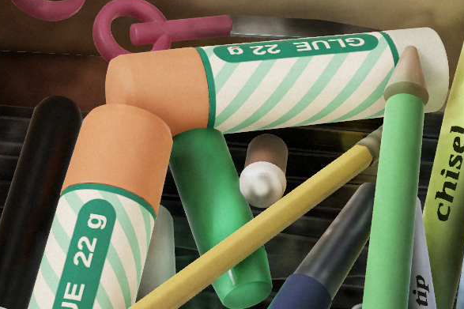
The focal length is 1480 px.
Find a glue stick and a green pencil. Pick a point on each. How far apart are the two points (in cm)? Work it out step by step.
Glue stick: at (296, 81), depth ≈ 43.4 cm
Green pencil: at (393, 173), depth ≈ 41.0 cm
Difference across the image ≈ 3.7 cm
Depth difference = 43.4 − 41.0 = 2.4 cm
Total distance = √(difference across the image² + depth difference²) = √(3.7² + 2.4²) = 4.4 cm
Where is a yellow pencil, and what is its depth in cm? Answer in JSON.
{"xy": [265, 224], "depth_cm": 40.4}
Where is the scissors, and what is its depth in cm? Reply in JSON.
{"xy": [161, 31], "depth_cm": 46.0}
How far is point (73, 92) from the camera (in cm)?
50.5
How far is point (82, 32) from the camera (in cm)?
50.4
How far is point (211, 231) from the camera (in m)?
0.409
